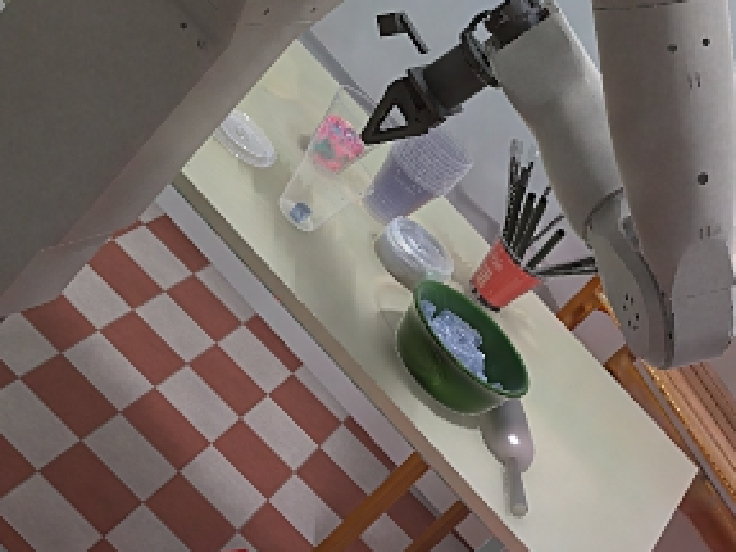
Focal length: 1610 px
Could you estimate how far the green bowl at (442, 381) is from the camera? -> Roughly 1.76 m
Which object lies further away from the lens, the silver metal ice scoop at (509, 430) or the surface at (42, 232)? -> The silver metal ice scoop at (509, 430)
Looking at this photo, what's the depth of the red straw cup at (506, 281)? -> Roughly 2.07 m
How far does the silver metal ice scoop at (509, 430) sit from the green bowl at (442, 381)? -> Roughly 0.10 m
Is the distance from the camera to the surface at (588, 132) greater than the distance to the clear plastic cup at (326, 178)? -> No
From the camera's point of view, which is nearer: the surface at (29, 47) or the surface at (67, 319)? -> The surface at (29, 47)
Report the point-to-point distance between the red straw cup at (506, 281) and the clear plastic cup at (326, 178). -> Roughly 0.35 m
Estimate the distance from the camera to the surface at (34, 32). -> Roughly 1.48 m
